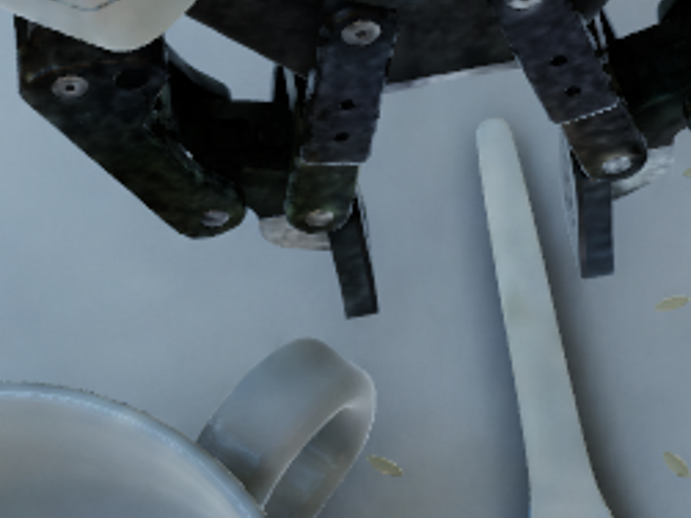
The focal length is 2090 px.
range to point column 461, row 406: 0.46 metres.
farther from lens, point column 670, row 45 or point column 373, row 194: Point column 373, row 194.
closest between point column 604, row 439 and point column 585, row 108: Point column 585, row 108.
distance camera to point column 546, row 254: 0.47 metres.
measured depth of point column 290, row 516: 0.42 metres.
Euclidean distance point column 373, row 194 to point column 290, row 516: 0.09 metres.
